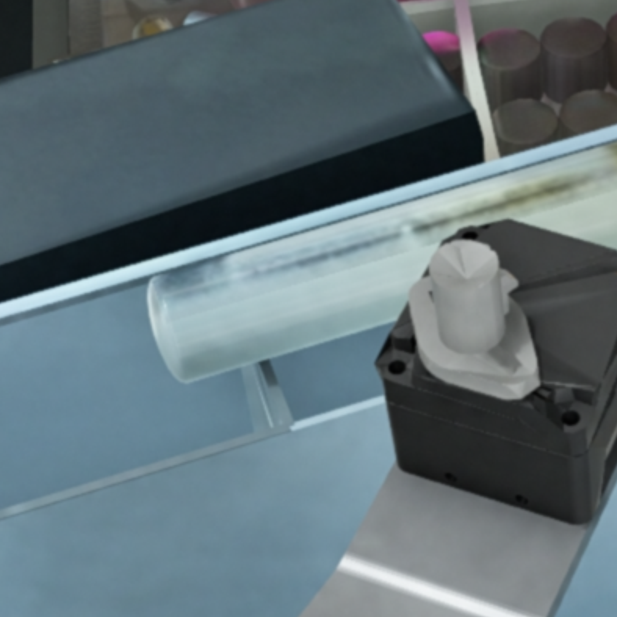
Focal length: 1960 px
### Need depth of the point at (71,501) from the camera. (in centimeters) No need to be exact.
30 cm

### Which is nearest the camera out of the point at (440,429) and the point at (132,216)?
the point at (440,429)

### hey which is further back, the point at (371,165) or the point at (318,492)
the point at (371,165)

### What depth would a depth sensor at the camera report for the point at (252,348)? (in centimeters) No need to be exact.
31 cm

